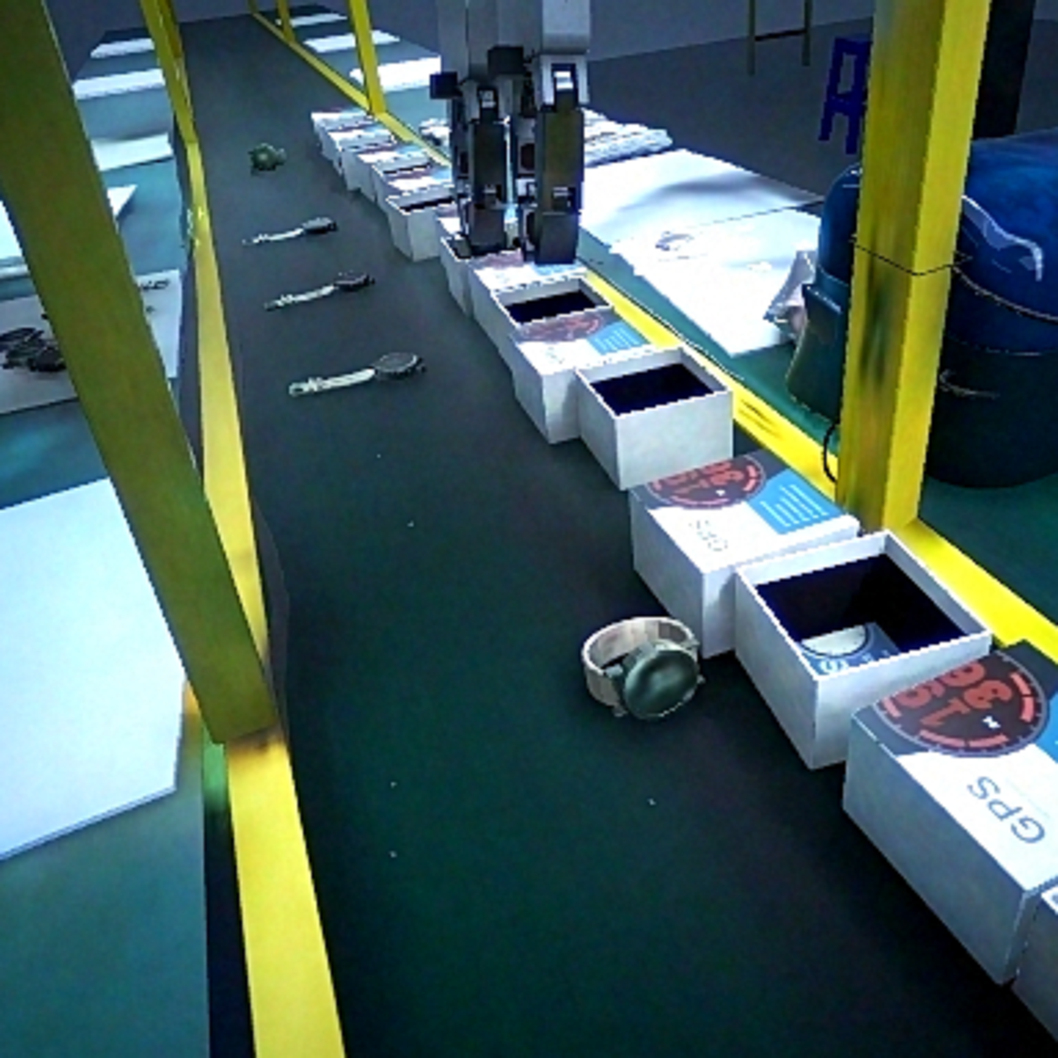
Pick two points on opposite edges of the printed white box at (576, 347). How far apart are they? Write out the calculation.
Real size ≈ 12.1 cm
Edge pixels: (523, 406), (612, 308)
Size in the image = √((612 − 523)² + (406 − 308)²) = 132 px
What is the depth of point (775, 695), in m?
0.49
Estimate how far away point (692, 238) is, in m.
1.14
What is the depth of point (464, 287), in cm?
101.0
